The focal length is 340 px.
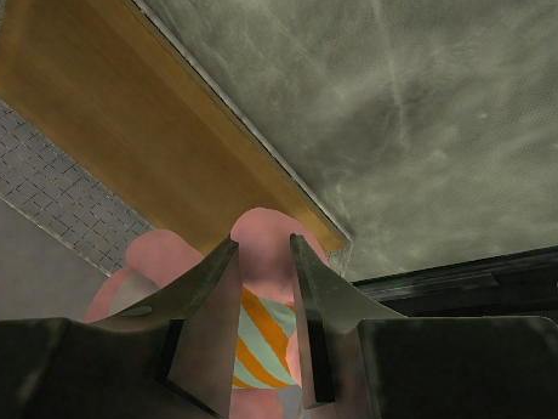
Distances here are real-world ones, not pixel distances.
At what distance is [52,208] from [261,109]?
0.889 feet

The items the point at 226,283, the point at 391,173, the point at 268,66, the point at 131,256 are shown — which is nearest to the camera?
the point at 226,283

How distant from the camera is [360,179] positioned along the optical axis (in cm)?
25.0

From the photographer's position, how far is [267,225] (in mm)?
141

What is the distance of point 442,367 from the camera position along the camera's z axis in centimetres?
3.0

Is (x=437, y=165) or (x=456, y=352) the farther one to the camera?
(x=437, y=165)

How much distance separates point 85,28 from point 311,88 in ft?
0.507

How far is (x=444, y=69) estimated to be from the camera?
0.583ft

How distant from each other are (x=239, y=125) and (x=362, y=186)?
101 mm

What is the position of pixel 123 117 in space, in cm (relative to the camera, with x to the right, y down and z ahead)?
(-12.3, -7.4, 27.6)

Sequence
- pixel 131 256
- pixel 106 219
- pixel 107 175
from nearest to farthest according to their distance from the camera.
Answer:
pixel 131 256
pixel 107 175
pixel 106 219

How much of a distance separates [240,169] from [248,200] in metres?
0.034

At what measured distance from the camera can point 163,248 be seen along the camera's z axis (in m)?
0.187

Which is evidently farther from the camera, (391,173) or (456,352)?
(391,173)

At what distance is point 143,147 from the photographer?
29.4 cm

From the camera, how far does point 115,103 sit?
0.269 meters

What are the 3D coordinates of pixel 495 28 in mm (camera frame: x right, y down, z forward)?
(105, -87, 157)

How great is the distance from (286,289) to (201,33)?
170mm

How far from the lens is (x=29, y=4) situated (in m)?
0.232

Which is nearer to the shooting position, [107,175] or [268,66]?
[268,66]

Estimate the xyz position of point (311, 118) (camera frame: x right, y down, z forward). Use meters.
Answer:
(0.022, -0.062, 0.229)

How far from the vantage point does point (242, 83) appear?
230 millimetres

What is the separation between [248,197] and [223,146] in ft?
0.167
